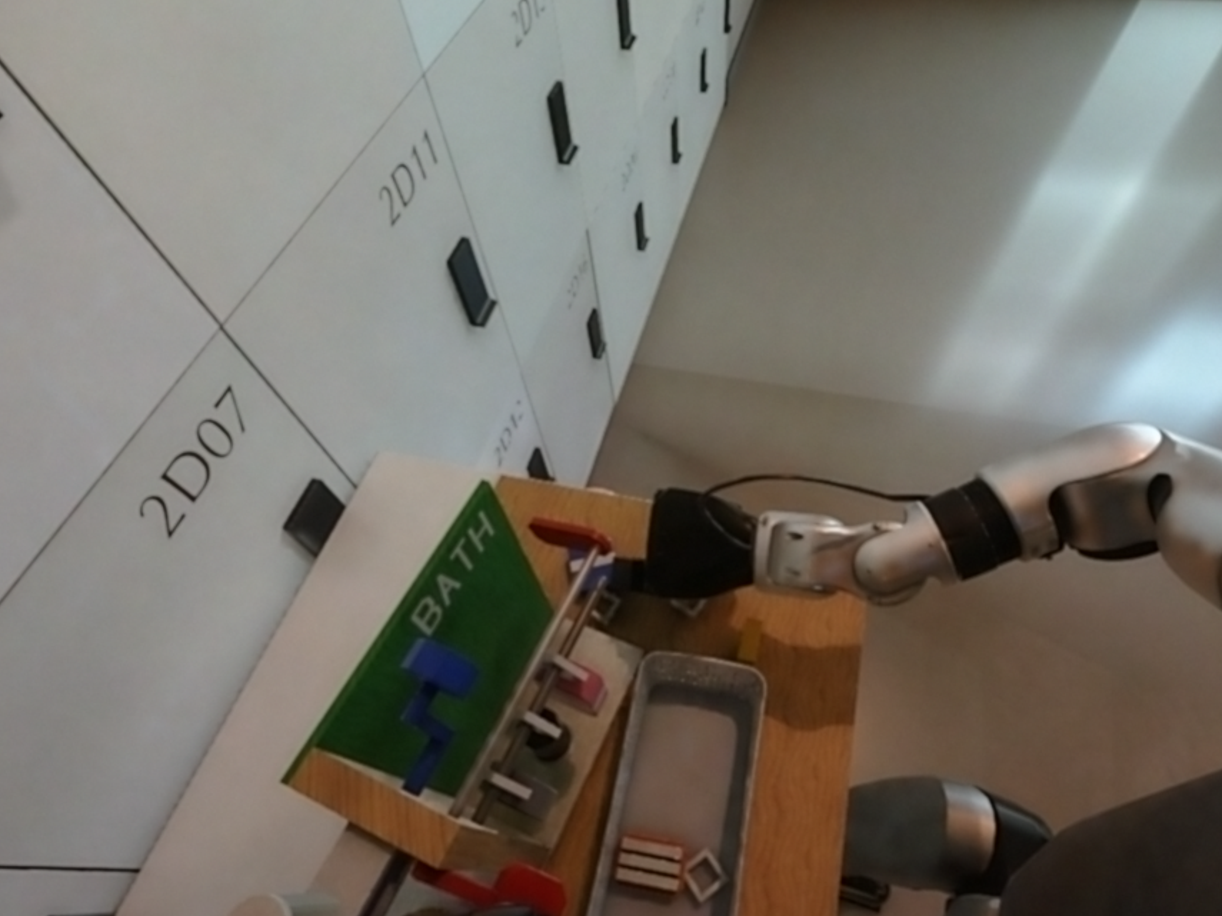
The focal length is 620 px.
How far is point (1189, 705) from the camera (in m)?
1.232
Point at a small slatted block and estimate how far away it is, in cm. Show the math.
Position in the image: (648, 862)
Edges: (616, 857), (728, 880)
Span in the image = √((728 - 616)² + (880 - 857)²) = 114 px
Physical span ≈ 8.2 cm
Depth = focal length × physical span / span in the image = 620 × 8.2 / 114 = 44.6 cm
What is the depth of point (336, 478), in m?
0.649
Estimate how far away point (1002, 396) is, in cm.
163.1
